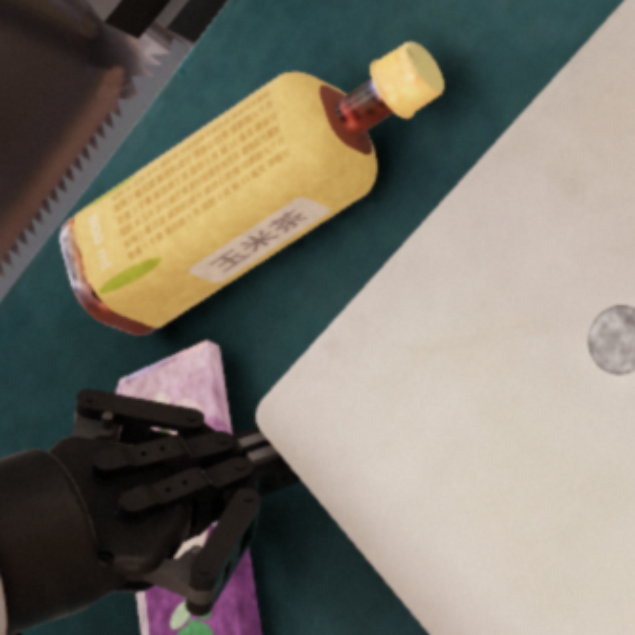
Could you estimate how much farther pixel <124, 159> is from the camera than pixel <538, 365>? Tell me briefly. Pixel <124, 159> sits deeper in the scene than pixel <538, 365>, by 0.2 m.
Could you estimate how much farther pixel <105, 325> is from the camera than pixel <563, 500>? Tell me briefly. Pixel <105, 325> sits deeper in the scene than pixel <563, 500>, by 0.2 m.
i need the depth for pixel <10, 504>
Tell me briefly. Along the camera's viewing axis, pixel <10, 504> is 1.2 m out.
Looking at this photo, what's the depth of pixel <48, 302>? Tell me briefly. The range from the camera to pixel <48, 302> is 1.5 m.
